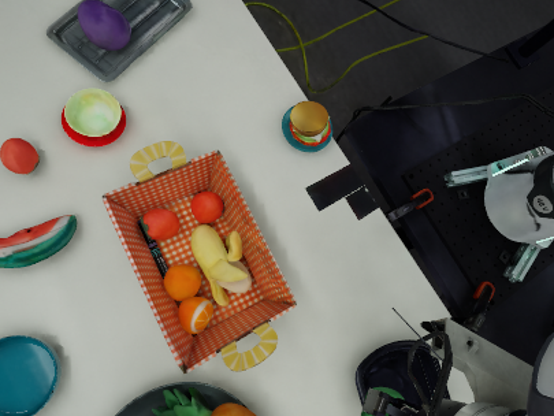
Input: Of the red fruit near x=168, y=223 and the teal plate near x=289, y=134, which one is farther from the camera?
A. the teal plate
B. the red fruit
Output: A
Input: Does pixel x=167, y=333 appear deeper in the image than the bowl near x=92, y=111?
A. Yes
B. No
Output: B
Input: Please give distance of the bowl near x=92, y=111 from the red fruit near x=168, y=223.
A. 12.3 centimetres
B. 24.5 centimetres
C. 48.6 centimetres
Output: B
Input: Give the 3D distance separating the teal plate near x=289, y=134 and the plush watermelon slice near x=12, y=256.
A. 88.3 centimetres
B. 164.8 centimetres
C. 47.3 centimetres
D. 25.4 centimetres
Output: C
Input: How far into the scene is the plush watermelon slice near x=12, y=256, counting from the camera?
A. 122.0 centimetres
B. 253.8 centimetres
C. 58.7 centimetres
Output: C
